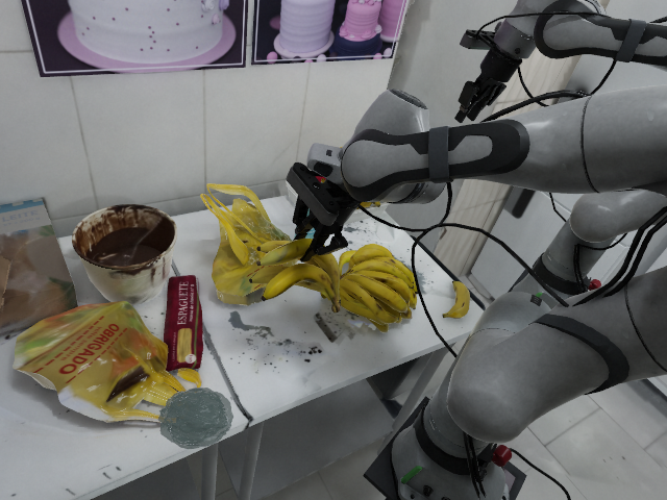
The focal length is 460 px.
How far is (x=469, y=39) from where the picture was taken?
1.027m

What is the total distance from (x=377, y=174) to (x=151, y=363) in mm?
601

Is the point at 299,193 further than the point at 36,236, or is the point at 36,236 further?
the point at 36,236

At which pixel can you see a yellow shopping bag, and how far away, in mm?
[91,356], 821 mm

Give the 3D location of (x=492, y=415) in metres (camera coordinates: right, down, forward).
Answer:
(0.190, 0.197, 0.556)

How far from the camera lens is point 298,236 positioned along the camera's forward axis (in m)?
0.894

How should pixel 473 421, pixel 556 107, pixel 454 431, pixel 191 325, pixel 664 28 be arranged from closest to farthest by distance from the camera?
pixel 556 107
pixel 473 421
pixel 454 431
pixel 664 28
pixel 191 325

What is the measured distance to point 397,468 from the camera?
0.846 meters

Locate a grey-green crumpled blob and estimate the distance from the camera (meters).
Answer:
(208, 423), 0.827 meters

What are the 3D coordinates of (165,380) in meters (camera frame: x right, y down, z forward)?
(-0.332, 0.258, 0.904)

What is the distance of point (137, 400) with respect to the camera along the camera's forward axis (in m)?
0.857

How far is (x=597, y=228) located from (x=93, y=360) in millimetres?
1021

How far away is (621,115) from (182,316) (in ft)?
2.904

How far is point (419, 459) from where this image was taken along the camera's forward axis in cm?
78.6

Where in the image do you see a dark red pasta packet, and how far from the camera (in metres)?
(183, 317), 1.026 metres

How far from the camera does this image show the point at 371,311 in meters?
1.048

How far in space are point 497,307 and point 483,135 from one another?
0.901 feet

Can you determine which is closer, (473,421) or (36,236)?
(473,421)

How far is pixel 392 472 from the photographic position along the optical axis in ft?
2.819

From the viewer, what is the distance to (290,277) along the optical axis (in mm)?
859
